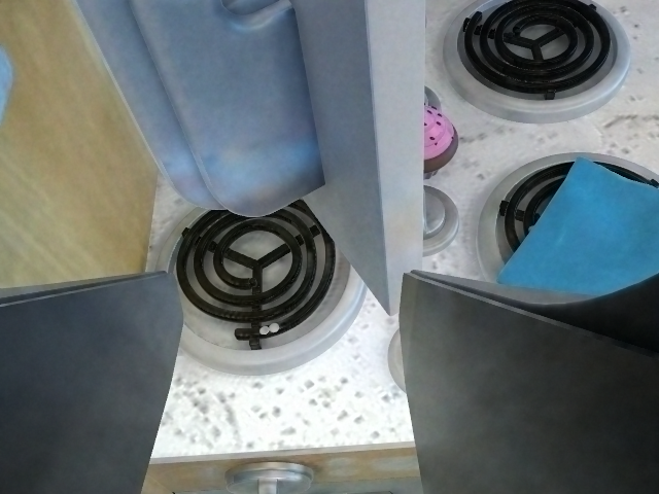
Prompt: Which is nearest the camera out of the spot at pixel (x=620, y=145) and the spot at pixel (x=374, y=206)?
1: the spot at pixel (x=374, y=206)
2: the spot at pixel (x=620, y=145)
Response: 1: the spot at pixel (x=374, y=206)

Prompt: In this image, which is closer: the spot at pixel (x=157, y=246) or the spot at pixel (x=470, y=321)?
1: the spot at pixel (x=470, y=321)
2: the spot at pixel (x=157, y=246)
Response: 1: the spot at pixel (x=470, y=321)

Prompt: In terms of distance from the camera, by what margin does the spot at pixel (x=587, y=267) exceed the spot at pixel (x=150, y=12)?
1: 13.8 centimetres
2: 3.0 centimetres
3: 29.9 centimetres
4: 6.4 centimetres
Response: 3: 29.9 centimetres

